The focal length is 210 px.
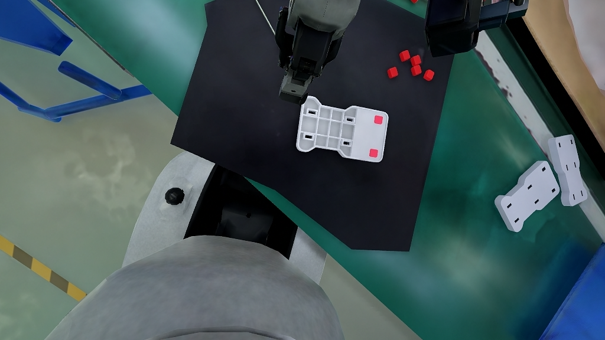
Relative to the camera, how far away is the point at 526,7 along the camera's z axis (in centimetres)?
12.8

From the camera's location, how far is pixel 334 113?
288 millimetres

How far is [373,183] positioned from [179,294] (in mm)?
262

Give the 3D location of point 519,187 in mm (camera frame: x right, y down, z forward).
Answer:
(373, 30, 366)

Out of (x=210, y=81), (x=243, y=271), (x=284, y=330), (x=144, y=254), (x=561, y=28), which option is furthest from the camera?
(x=144, y=254)

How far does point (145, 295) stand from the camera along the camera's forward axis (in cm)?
11.8

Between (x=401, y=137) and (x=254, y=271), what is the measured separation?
272 millimetres

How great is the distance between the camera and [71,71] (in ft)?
2.018

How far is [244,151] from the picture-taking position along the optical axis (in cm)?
26.9

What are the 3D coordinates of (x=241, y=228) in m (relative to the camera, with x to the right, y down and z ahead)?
(-0.205, 0.199, 0.721)

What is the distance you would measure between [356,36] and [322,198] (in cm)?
22.8

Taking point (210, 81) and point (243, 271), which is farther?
point (210, 81)

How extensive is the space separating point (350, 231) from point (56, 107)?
1.101 m

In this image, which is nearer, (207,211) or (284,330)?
(284,330)

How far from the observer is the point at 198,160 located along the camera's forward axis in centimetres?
62.5

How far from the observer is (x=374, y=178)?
1.017ft

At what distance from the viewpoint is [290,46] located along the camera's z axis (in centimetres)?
16.1
